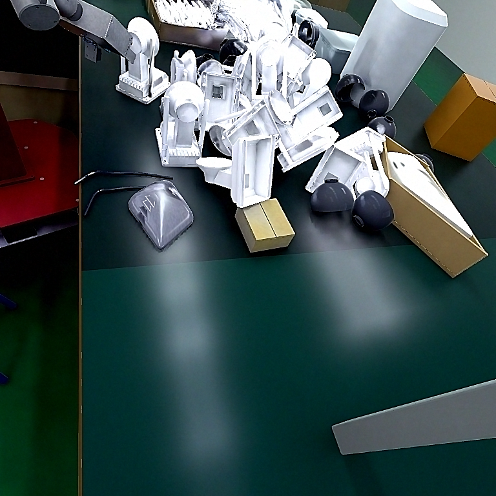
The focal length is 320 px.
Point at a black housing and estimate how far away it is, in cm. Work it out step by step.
Location: (372, 101)
Endpoints: (359, 104), (389, 104)
Apparent span = 389 - 359 = 30 px
Physical span ~ 9.8 cm
Distance = focal length * physical span / apparent span = 320 * 9.8 / 30 = 104.5 cm
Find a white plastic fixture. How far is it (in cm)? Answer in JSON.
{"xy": [263, 120], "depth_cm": 72.1}
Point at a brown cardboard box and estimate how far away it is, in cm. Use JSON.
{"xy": [209, 41], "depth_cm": 110.3}
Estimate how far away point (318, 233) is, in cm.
74.0
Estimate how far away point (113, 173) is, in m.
0.674
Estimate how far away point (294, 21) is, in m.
1.519
